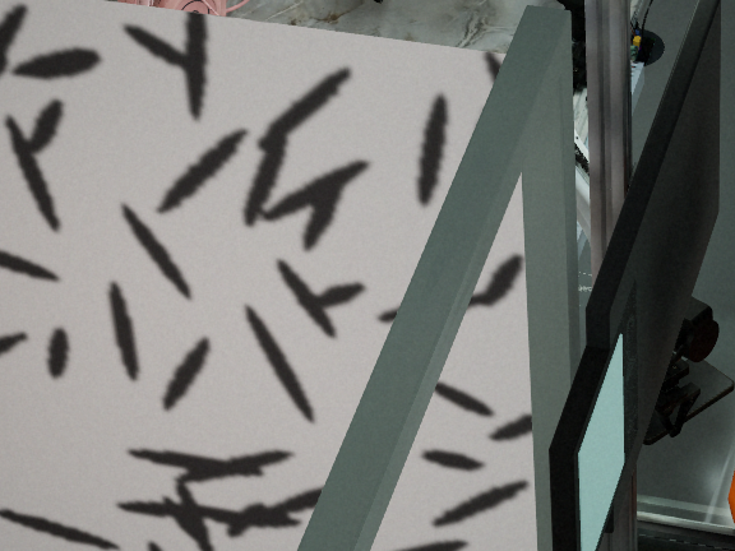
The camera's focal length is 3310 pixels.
The distance from the camera to point (629,128) comes out to 11.9 feet.
Point (296,23) sits 16.0 feet from the camera.
Seen from the camera, point (573,47) lies at a depth of 15.6 feet.
The estimated depth of point (660,51) from the camera is 15.9 feet.
From the lens, point (290,3) is about 16.1 feet away.
A straight line from point (290,3) to point (660,51) would be 1.8 feet long.
The vector from point (692,332) to point (629,128) has a length of 1.5 feet.
A string stretched from point (296,23) to point (573,47) would measure 1.4 feet.
